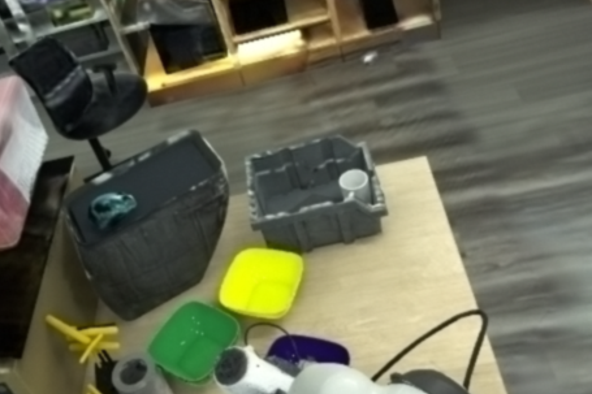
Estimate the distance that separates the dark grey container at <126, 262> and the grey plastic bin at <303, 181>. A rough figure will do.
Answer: approx 0.6 m
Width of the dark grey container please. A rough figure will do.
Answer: About 0.4 m across.
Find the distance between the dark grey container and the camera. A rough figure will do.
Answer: That's 1.9 m.
